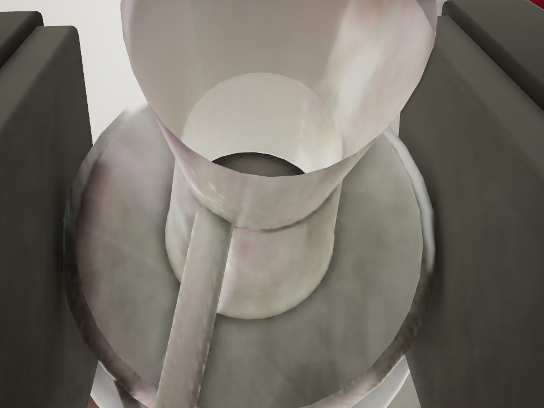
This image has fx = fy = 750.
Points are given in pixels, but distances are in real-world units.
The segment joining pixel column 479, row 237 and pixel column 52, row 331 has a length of 1.1in.
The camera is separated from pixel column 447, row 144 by 1.9in.
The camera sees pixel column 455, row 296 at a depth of 1.9in.
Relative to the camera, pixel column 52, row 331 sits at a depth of 1.9in.
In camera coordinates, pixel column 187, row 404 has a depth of 1.0in.
